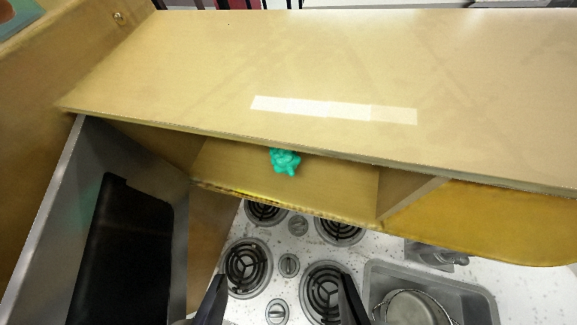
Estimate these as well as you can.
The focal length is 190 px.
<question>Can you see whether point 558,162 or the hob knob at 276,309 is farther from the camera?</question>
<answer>Farther: the hob knob at 276,309</answer>
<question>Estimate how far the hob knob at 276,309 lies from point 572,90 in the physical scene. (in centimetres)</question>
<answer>It's about 50.6 cm.</answer>
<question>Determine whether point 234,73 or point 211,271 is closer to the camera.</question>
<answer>Point 234,73 is closer to the camera.</answer>
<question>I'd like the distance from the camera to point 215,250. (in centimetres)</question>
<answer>It's 45.7 cm away.</answer>
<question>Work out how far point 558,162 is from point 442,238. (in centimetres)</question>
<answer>It's about 18.1 cm.</answer>
